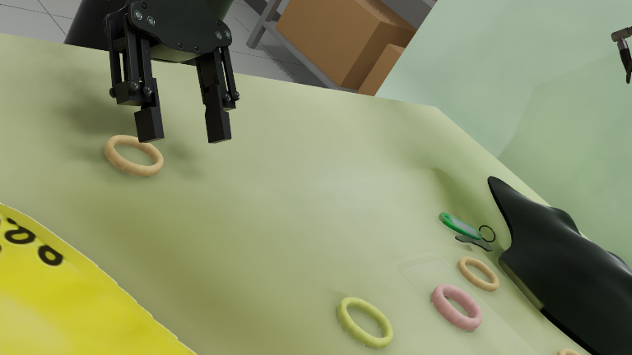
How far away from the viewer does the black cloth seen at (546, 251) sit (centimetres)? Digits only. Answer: 71.2
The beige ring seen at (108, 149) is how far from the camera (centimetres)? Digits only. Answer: 44.9
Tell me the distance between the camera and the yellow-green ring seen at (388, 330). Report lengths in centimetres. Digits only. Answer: 44.9
